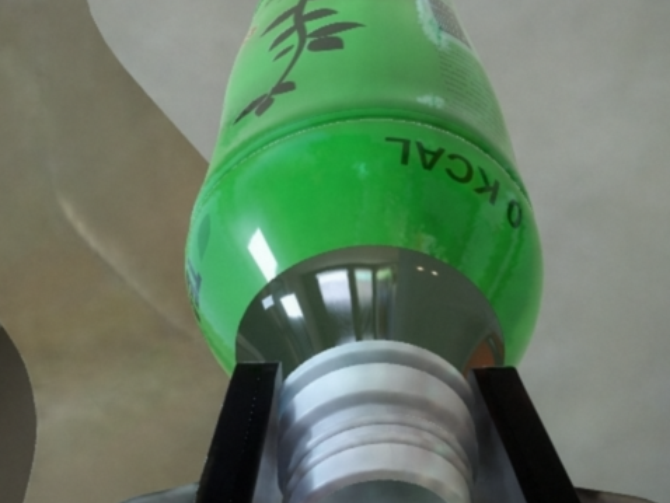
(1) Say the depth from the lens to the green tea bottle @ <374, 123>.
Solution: about 14.5 centimetres
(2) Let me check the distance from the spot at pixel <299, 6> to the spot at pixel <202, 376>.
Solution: about 56.2 centimetres
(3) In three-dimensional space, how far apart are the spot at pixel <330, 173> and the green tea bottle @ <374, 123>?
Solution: about 1.3 centimetres
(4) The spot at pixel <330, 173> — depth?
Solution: about 13.9 centimetres
